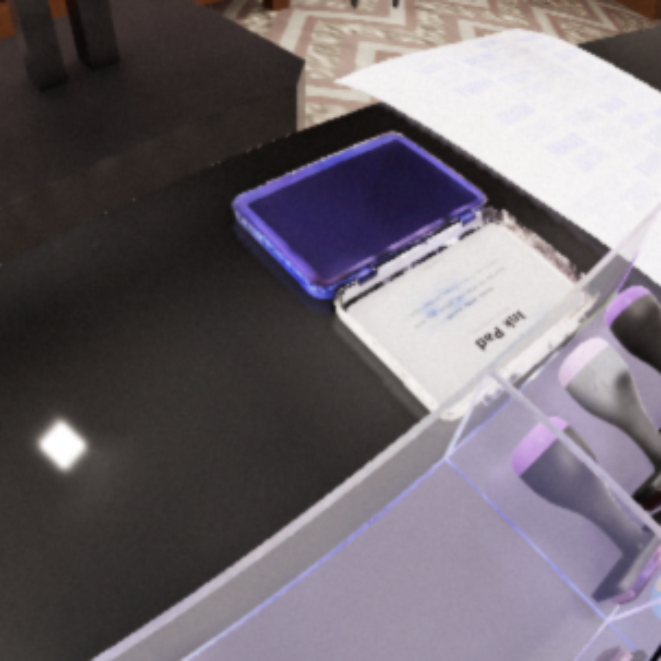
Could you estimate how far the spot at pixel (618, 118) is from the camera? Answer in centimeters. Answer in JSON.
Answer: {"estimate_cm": 32.4}
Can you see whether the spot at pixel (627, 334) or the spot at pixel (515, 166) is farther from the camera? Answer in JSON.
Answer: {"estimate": "spot at pixel (515, 166)"}
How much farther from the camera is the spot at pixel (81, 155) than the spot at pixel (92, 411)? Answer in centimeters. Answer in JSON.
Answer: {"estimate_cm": 47.4}
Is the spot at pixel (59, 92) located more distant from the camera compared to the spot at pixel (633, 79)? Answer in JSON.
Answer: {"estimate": true}
